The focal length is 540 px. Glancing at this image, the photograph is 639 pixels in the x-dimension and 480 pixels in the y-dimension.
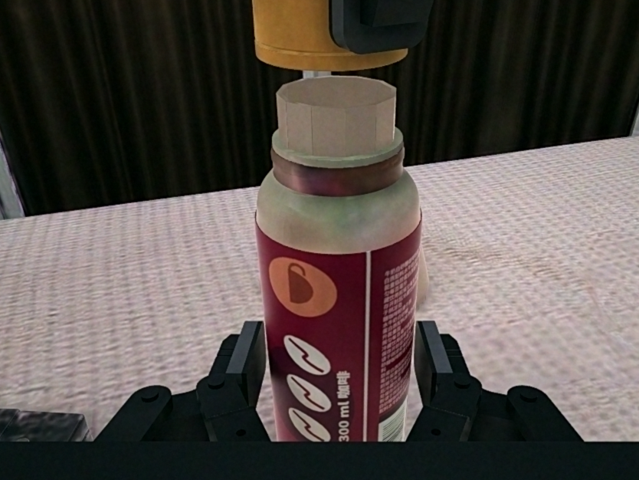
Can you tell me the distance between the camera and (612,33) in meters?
0.625

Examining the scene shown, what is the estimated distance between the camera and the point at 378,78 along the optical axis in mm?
869

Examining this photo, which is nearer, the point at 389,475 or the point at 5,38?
the point at 389,475

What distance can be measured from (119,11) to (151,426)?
753 millimetres

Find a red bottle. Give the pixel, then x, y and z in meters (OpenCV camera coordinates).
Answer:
[349,267], at (0.009, 0.008, 0.152)

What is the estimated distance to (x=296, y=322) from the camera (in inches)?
6.59

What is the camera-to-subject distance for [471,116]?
31.39 inches

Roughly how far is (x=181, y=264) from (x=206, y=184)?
60.2 centimetres

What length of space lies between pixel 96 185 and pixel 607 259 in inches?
30.10

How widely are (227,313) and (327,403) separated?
0.173 meters

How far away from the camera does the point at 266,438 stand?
0.135 m

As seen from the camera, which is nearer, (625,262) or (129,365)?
(129,365)

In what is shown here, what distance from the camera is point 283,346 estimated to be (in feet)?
0.581

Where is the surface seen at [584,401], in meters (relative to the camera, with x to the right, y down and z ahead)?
(0.137, 0.083, 0.272)

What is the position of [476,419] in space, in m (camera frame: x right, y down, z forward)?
(0.046, 0.053, 0.157)

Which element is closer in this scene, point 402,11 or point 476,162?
point 402,11

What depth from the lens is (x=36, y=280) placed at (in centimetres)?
37.8

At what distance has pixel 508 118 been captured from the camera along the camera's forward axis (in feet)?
2.493
